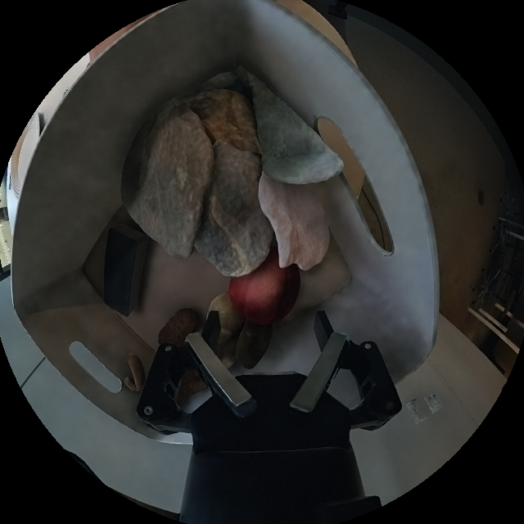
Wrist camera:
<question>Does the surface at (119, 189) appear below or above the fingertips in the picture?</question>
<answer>In the picture, the surface at (119, 189) is above the fingertips.</answer>
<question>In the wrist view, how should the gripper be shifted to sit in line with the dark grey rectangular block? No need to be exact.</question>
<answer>Move 17cm left and 4cm up.</answer>
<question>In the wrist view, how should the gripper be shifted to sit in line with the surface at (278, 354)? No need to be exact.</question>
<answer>Move 2cm right and 8cm down.</answer>
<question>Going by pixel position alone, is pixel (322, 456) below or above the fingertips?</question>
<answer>In the picture, pixel (322, 456) is below the fingertips.</answer>
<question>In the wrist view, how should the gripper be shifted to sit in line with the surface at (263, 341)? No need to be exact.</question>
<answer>Move 0cm left and 5cm down.</answer>
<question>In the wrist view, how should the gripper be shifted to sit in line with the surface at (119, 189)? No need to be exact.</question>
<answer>Move 17cm left and 12cm up.</answer>
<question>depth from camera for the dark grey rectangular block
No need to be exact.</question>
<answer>Somewhere near 19cm.</answer>
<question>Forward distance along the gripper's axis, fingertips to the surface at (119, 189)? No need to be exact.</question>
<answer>Around 4cm to go.</answer>
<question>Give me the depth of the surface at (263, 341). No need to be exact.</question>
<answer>19cm from the camera.</answer>
